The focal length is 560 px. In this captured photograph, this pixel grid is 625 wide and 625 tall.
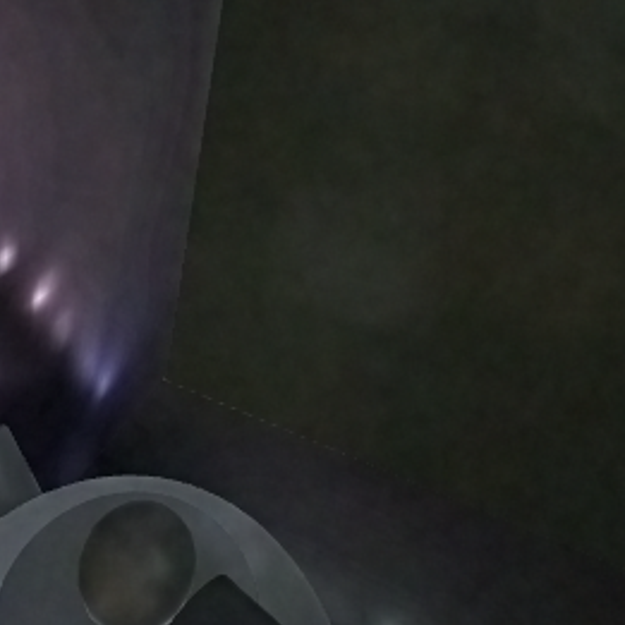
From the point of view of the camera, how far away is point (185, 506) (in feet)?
0.471

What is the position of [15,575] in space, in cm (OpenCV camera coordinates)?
(-6.2, 5.7, 11.8)

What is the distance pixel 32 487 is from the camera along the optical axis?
0.155 metres

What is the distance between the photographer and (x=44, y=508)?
14.0 centimetres

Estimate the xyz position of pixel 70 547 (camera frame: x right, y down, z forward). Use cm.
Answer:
(-5.4, 5.4, 12.6)

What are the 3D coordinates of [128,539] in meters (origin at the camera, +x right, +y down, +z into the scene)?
(-0.035, 0.044, 0.108)

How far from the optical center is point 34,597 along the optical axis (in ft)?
0.379

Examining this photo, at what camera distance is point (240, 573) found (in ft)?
0.438

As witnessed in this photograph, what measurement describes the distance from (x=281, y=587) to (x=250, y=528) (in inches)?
0.69

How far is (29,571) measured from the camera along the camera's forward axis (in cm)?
11.9

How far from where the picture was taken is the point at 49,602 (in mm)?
115

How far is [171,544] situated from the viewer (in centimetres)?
11.1

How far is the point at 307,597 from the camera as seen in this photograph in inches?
5.90
